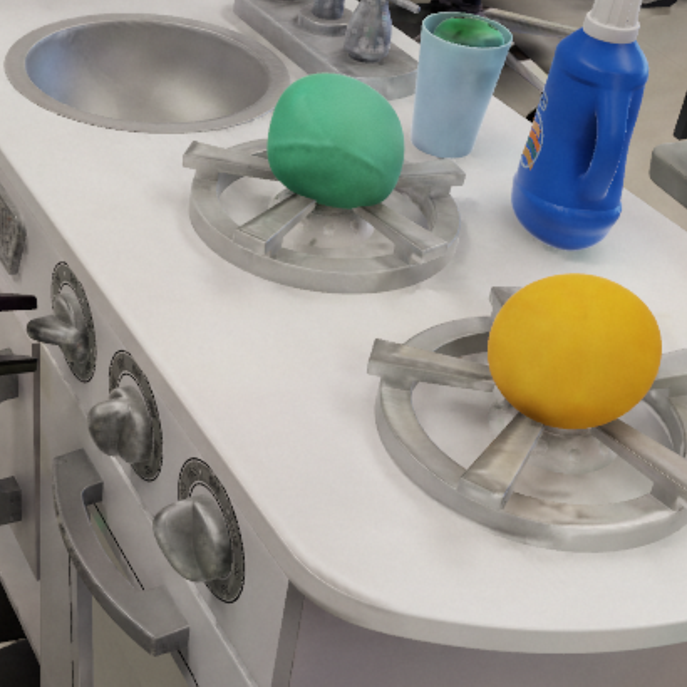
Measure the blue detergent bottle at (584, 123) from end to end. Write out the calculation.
Actual size ~ 10.0 cm
Endpoints: (553, 247), (605, 41)
Size in pixels = sqrt((605 - 553)**2 + (247 - 41)**2) = 212 px
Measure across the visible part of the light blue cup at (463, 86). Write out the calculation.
Actual size ~ 4.1 cm
Endpoints: (417, 80), (494, 91)
Size in pixels = sqrt((494 - 417)**2 + (91 - 80)**2) = 78 px
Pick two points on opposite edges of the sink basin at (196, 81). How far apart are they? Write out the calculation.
Actual size ~ 16.5 cm
Endpoints: (5, 73), (289, 73)
Size in pixels = 289 - 5 = 284 px
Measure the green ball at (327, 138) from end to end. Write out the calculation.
Actual size ~ 6.3 cm
Endpoints: (269, 124), (403, 157)
Size in pixels = sqrt((403 - 269)**2 + (157 - 124)**2) = 138 px
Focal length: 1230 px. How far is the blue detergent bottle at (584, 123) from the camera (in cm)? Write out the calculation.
Depth = focal length * actual size / size in pixels = 1230 * 10.0 / 212 = 58.0 cm
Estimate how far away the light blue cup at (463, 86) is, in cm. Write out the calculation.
Depth = focal length * actual size / size in pixels = 1230 * 4.1 / 78 = 64.7 cm
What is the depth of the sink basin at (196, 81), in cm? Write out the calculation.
Depth = focal length * actual size / size in pixels = 1230 * 16.5 / 284 = 71.5 cm
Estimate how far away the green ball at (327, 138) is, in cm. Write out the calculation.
Depth = focal length * actual size / size in pixels = 1230 * 6.3 / 138 = 56.2 cm
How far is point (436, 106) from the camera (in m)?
0.656
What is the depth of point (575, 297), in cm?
44.3
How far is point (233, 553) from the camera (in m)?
0.475
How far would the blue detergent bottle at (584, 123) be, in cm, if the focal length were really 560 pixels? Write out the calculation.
Depth = focal length * actual size / size in pixels = 560 * 10.0 / 212 = 26.4 cm
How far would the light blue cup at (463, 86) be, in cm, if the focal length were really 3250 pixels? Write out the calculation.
Depth = focal length * actual size / size in pixels = 3250 * 4.1 / 78 = 170.8 cm
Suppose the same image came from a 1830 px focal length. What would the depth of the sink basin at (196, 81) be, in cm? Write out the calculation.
Depth = focal length * actual size / size in pixels = 1830 * 16.5 / 284 = 106.3 cm
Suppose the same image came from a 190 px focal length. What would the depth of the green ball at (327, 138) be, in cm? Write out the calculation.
Depth = focal length * actual size / size in pixels = 190 * 6.3 / 138 = 8.7 cm
